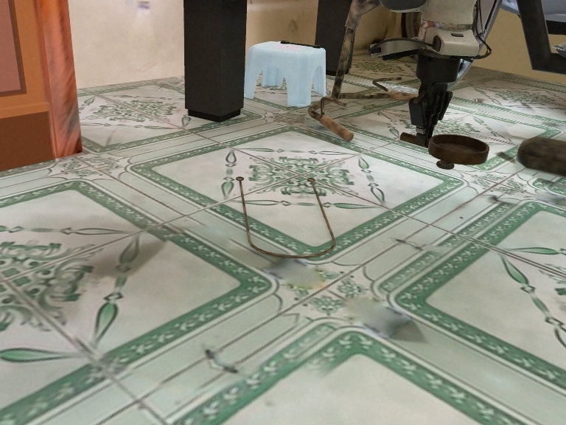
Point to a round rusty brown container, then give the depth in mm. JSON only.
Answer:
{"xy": [454, 145], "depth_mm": 1071}

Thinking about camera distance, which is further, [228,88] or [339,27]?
[339,27]

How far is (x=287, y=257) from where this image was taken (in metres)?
0.818

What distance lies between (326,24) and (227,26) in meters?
0.771

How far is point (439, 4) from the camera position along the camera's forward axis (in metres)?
0.917

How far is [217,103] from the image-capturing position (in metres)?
1.402

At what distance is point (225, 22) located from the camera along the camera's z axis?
1325 millimetres

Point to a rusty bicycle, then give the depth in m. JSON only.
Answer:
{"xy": [346, 133], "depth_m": 1.334}

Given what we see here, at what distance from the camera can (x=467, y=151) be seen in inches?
41.10

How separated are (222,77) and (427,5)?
59.7 centimetres

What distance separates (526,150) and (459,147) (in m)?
0.260

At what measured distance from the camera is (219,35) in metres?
1.328

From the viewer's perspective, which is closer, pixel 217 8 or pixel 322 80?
pixel 217 8

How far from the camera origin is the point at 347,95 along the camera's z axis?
5.399ft

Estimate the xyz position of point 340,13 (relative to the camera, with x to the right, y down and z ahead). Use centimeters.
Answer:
(20.6, -71.8, 196.9)

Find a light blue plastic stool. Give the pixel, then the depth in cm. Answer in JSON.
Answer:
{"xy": [275, 61], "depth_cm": 160.4}

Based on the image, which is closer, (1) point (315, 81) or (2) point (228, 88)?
(2) point (228, 88)

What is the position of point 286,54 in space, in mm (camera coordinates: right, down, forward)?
(10, -461, 1589)

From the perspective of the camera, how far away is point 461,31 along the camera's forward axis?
92.6 centimetres

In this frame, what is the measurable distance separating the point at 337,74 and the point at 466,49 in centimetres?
65.8
